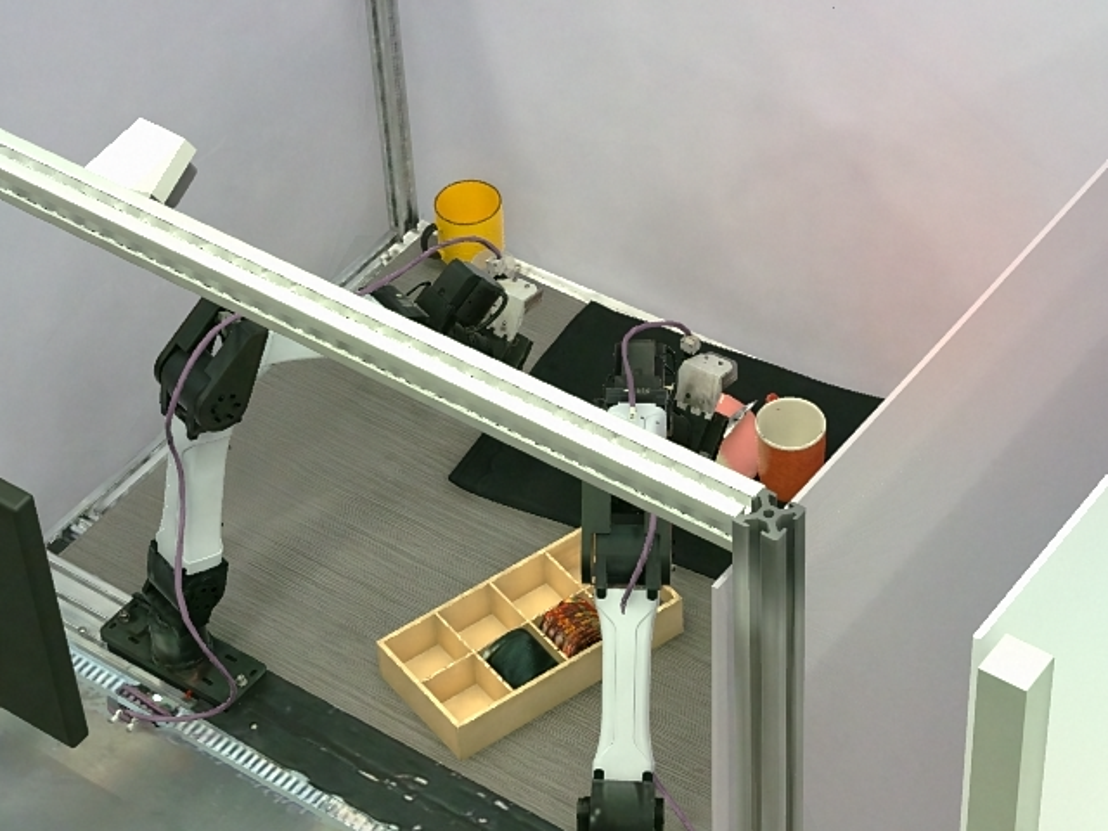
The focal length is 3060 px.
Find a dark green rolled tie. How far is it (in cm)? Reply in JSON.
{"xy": [521, 650], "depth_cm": 338.1}
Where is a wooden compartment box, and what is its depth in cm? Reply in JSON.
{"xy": [466, 715], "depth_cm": 339.1}
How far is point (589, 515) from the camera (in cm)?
310.6
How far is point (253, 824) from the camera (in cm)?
329.9
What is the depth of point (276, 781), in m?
3.344
